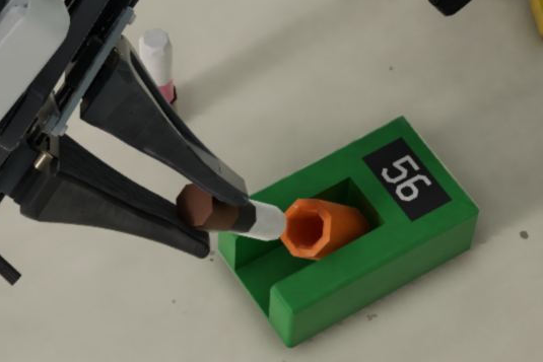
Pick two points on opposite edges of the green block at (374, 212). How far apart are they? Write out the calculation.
Physical span: about 9.6 cm
Endpoints: (243, 286), (449, 171)
Span in the image = sqrt((449 - 243)^2 + (286 - 171)^2) = 236 px
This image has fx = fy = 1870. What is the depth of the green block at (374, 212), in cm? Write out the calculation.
Distance from the camera = focal length * physical span / span in the image = 1870 * 9.6 / 236 = 76.1 cm
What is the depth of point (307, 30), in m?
0.840
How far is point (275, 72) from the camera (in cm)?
82.7
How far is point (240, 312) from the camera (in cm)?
76.2
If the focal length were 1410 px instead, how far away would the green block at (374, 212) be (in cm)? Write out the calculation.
Distance from the camera = focal length * physical span / span in the image = 1410 * 9.6 / 236 = 57.4 cm
